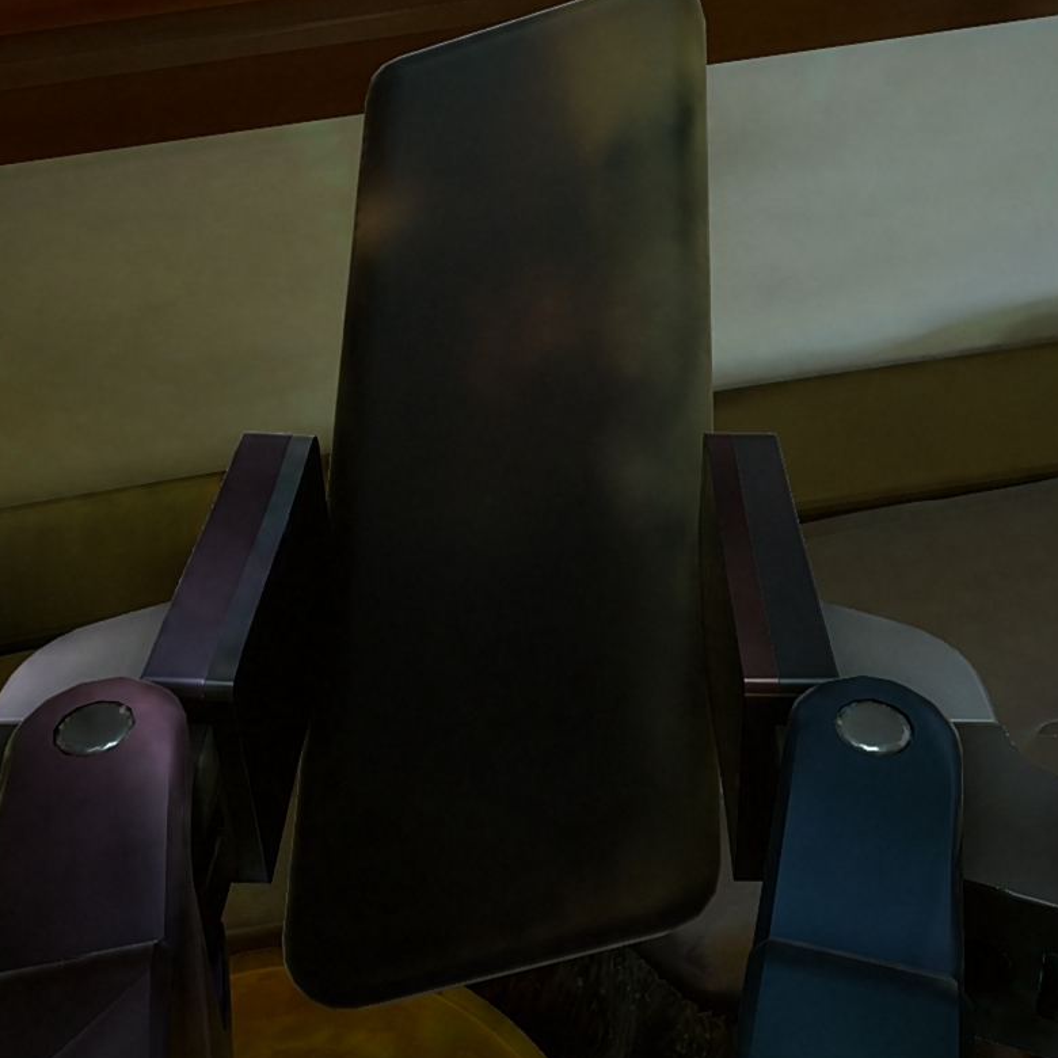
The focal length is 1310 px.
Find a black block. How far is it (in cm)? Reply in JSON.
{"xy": [524, 326], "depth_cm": 14.5}
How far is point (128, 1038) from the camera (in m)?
0.065
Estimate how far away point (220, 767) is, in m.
0.100
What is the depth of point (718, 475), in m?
0.121
